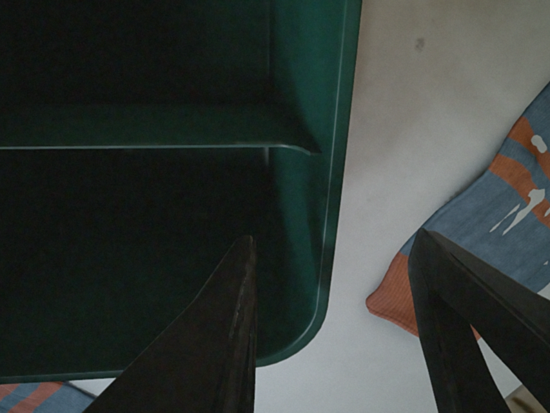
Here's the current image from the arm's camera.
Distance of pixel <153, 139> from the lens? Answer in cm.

10.9 cm, roughly.

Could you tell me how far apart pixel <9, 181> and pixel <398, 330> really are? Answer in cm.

It's about 21.2 cm.

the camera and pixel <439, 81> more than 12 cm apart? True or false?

True.

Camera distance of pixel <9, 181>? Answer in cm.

14.8 cm, roughly.

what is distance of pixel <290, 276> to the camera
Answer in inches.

That's 5.3 in.

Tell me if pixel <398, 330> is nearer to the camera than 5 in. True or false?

False.

